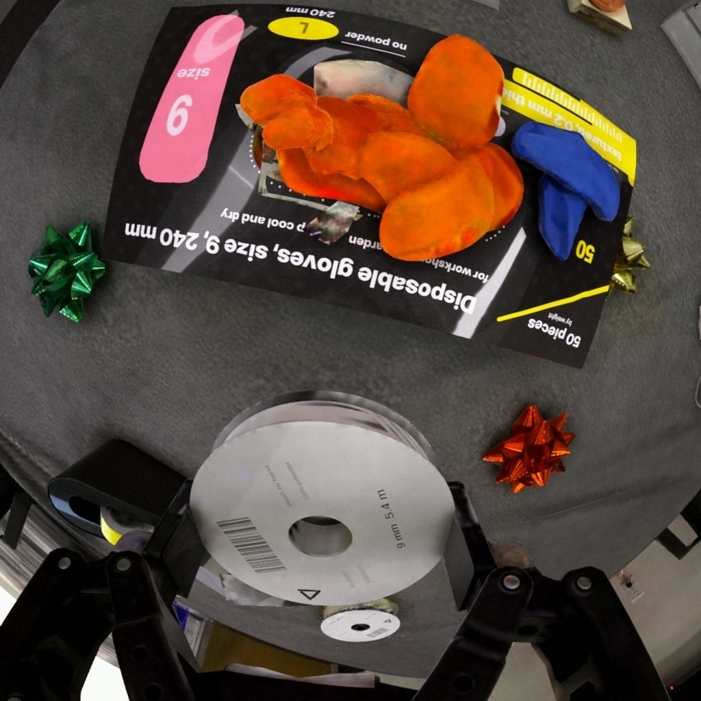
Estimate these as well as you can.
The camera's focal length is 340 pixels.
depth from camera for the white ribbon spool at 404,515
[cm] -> about 9.0 cm
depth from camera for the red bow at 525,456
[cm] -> about 21.4 cm
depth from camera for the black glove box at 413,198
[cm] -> about 10.9 cm
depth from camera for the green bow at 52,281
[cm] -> about 14.8 cm
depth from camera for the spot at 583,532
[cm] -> about 27.5 cm
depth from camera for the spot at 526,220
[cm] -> about 12.3 cm
